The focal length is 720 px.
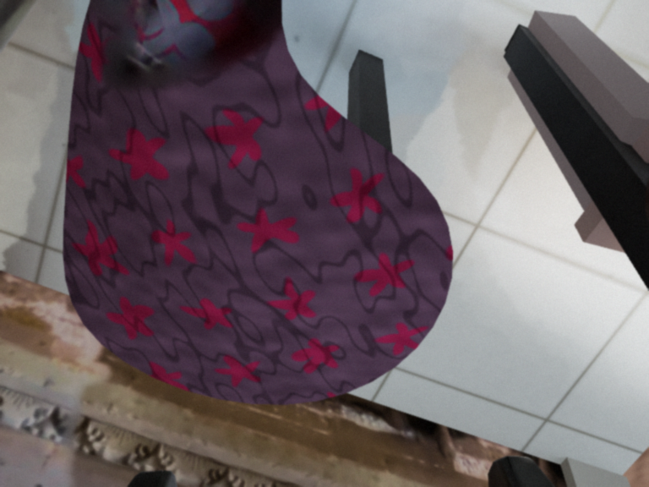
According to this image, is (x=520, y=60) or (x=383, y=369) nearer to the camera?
(x=383, y=369)

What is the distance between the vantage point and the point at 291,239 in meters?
0.56

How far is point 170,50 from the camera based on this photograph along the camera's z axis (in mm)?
486

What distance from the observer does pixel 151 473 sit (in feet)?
0.31

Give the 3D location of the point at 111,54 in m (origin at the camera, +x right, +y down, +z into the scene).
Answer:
(-0.150, -0.132, 0.502)

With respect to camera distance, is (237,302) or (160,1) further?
(237,302)

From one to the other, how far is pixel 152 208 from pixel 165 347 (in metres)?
0.15

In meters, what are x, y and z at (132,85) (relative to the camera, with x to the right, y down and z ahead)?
(-0.136, -0.111, 0.505)

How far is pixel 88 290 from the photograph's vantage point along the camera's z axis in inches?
24.51

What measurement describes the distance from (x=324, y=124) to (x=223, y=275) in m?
0.14

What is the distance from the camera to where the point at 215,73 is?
496 millimetres

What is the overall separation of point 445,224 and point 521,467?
0.49m

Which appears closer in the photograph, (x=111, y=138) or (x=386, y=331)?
(x=111, y=138)

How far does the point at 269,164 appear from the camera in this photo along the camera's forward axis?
53.1 cm

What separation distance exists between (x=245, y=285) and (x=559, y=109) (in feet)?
1.20

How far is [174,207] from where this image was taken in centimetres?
54.6

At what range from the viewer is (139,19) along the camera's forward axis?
0.48m

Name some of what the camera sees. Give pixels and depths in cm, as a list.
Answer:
- purple floral cushion (289, 220): 54.8 cm
